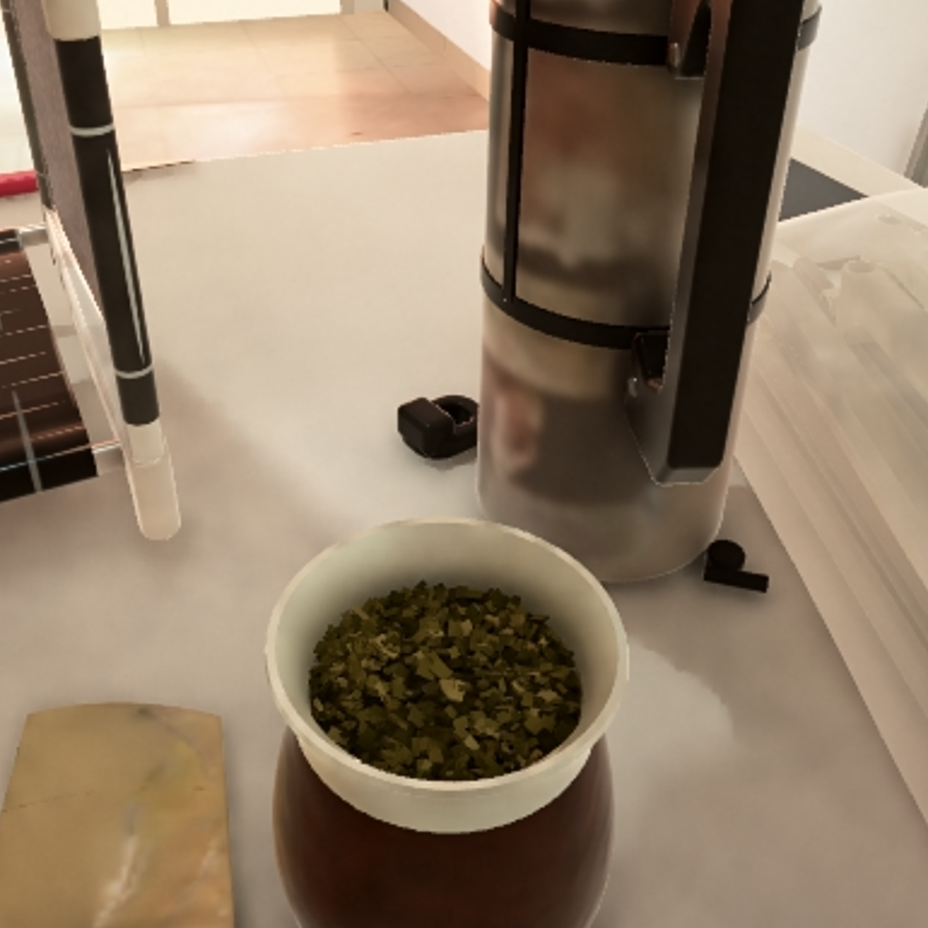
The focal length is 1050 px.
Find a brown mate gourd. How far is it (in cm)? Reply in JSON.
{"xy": [500, 854], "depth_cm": 22.5}
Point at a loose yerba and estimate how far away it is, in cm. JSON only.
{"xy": [473, 644], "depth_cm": 25.2}
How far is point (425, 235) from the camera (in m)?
0.68
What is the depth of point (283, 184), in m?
0.75
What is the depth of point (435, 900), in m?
0.23
